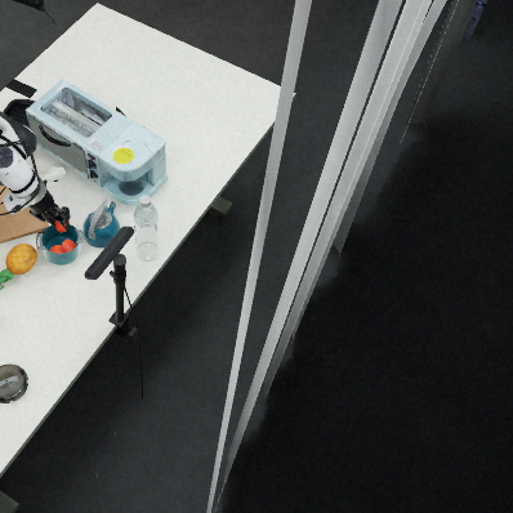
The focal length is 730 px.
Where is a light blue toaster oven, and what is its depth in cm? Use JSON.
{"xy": [138, 154], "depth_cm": 225.4}
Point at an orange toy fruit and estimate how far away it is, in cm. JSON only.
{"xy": [23, 254], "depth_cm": 220.1}
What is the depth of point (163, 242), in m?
2.316
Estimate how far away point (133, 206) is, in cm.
239.6
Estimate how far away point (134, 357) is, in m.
2.908
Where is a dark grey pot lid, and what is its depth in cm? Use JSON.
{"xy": [14, 382], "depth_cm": 204.2}
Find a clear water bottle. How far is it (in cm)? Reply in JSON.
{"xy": [147, 215], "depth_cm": 207.4}
